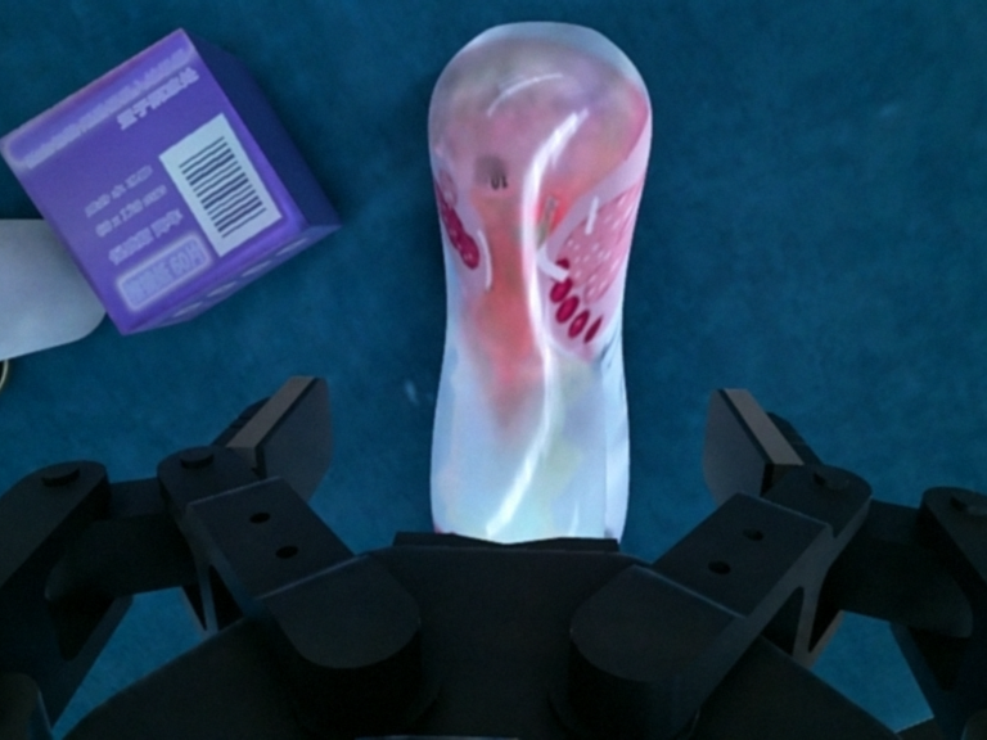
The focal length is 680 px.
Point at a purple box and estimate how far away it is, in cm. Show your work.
Location: (198, 208)
Endpoints: (64, 248), (277, 117)
Span in the image = √((277 − 64)² + (248 − 117)²) = 250 px
Actual span ≈ 7.9 cm
Distance from the camera = focal length × actual span ÷ span in the image = 680 × 7.9 ÷ 250 = 21.5 cm
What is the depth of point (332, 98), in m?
0.24
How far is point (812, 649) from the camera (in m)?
0.10
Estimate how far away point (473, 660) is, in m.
0.07
